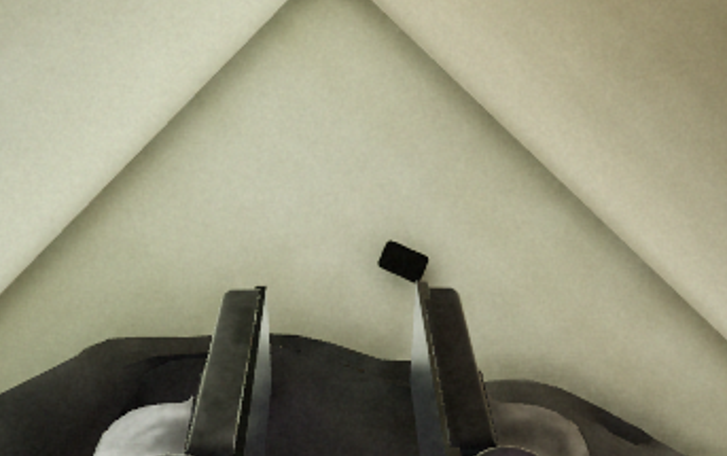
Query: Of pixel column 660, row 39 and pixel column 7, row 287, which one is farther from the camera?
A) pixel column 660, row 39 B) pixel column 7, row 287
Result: B) pixel column 7, row 287
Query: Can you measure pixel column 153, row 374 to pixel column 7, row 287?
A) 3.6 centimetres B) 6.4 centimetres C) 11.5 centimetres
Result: B) 6.4 centimetres
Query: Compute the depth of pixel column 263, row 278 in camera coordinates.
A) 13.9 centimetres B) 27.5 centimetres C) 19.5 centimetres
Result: C) 19.5 centimetres
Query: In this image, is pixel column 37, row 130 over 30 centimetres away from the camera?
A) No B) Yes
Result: A) No
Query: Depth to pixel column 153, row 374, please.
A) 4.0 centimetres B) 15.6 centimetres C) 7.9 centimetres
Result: B) 15.6 centimetres
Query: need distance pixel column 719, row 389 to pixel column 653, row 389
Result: 1.7 centimetres
